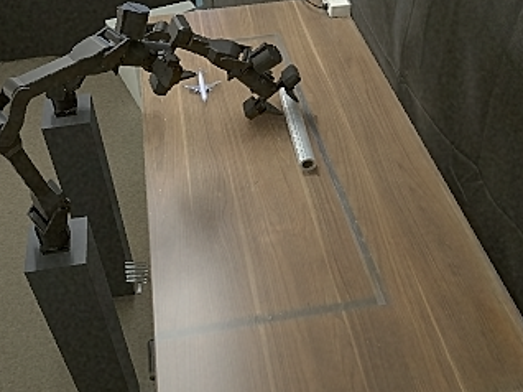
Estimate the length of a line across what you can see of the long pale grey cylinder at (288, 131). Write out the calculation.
Actual span: about 9.2 cm
Endpoints: (273, 138), (304, 125)
Span in the image = sqrt((304 - 273)^2 + (138 - 125)^2) = 34 px
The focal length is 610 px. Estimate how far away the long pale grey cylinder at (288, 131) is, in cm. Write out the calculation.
Distance from the camera = focal length * actual span / span in the image = 610 * 9.2 / 34 = 165.1 cm
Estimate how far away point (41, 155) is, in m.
2.958
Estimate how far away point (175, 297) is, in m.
1.307
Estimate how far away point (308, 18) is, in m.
2.110
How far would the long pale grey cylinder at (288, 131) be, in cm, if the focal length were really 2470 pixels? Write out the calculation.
Distance from the camera = focal length * actual span / span in the image = 2470 * 9.2 / 34 = 668.4 cm
